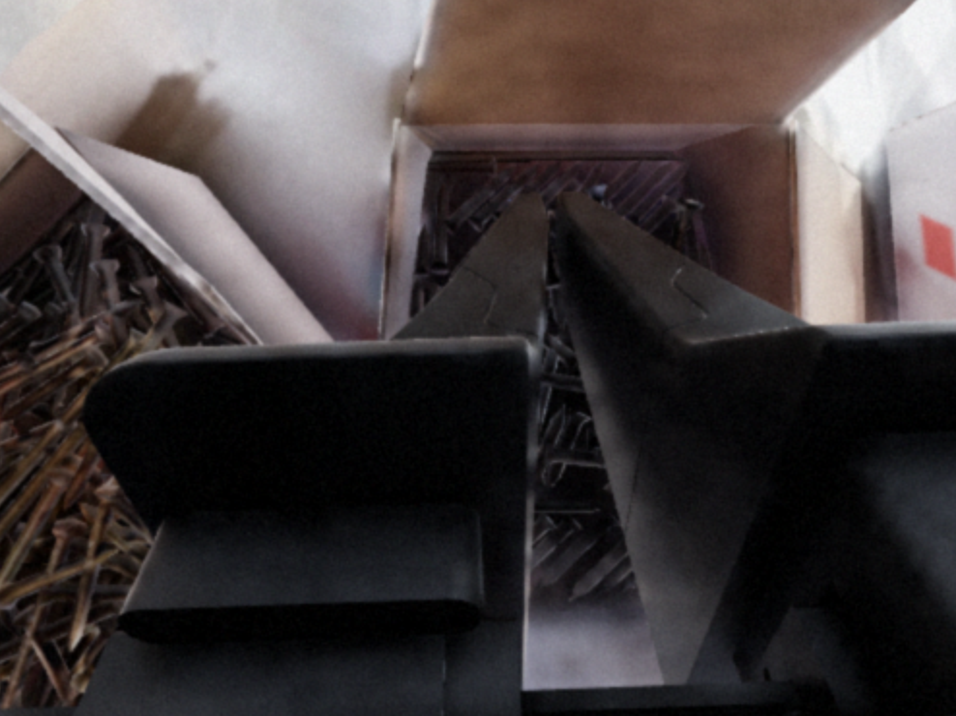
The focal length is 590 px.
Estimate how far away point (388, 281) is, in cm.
11.5
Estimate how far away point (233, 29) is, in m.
0.17
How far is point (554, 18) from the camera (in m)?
0.09
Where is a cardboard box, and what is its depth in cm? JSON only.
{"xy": [502, 8], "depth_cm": 9.1}
